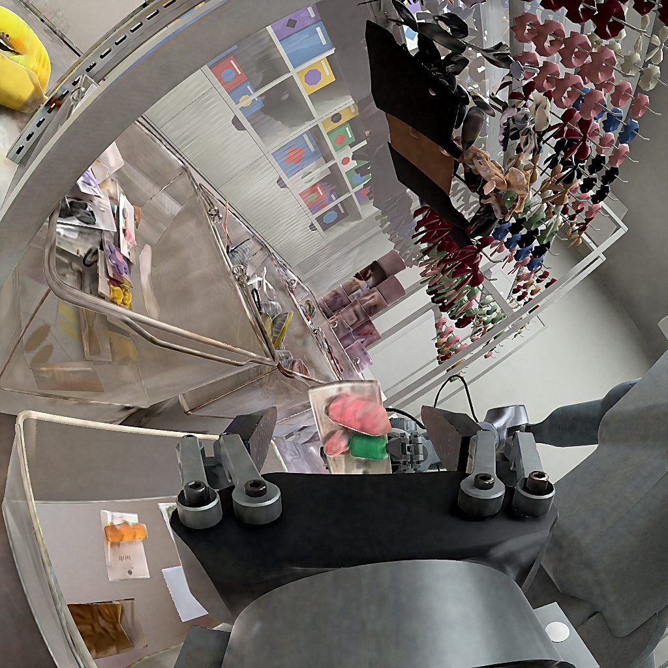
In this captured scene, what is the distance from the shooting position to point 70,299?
12.6cm

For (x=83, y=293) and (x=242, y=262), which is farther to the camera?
(x=242, y=262)

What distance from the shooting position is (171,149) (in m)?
0.415

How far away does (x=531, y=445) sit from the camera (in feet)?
0.277

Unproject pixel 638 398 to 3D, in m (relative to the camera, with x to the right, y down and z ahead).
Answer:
(0.379, 0.081, 0.293)

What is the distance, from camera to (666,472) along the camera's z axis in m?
0.165

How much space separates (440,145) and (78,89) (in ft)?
1.542

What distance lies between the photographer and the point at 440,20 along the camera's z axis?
0.839 ft

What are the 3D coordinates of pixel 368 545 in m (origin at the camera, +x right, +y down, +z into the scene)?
(0.007, 0.042, 0.058)

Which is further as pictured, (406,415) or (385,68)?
(406,415)

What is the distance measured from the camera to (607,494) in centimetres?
20.6

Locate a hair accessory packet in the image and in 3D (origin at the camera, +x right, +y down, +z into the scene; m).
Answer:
(340, 427), at (0.005, 0.075, 0.262)

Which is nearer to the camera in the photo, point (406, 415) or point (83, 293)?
point (83, 293)

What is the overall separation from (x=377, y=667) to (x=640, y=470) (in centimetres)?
32.8

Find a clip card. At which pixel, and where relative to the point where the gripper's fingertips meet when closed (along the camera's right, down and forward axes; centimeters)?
(119, 547), offset (-26.1, 21.0, 10.5)

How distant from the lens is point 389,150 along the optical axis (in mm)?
643

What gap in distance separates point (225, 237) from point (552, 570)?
0.580m

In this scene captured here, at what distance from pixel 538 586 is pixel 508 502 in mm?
306

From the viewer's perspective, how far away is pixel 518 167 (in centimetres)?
77.2
